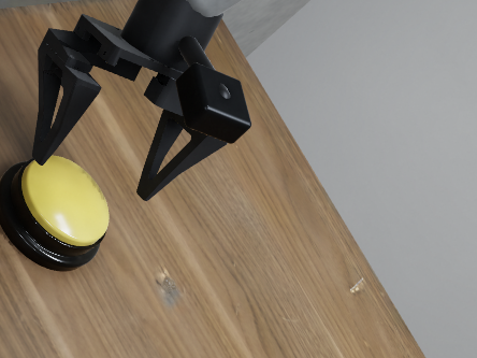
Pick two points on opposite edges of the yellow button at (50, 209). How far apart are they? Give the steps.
Real span ≈ 8.7 cm
Opposite edges: (9, 167), (95, 254)
Span in pixels = sqrt((95 - 9)^2 + (254 - 167)^2) = 122 px
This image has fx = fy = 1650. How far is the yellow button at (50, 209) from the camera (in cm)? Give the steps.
Depth = focal length * real span / span in pixels = 1650 * 8.7 / 122 = 117.7 cm
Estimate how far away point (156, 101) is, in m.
1.119
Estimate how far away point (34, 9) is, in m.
1.319
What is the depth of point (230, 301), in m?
1.285
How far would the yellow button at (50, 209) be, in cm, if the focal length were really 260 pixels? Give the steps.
Depth = focal length * real span / span in pixels = 260 * 8.7 / 122 = 18.5 cm
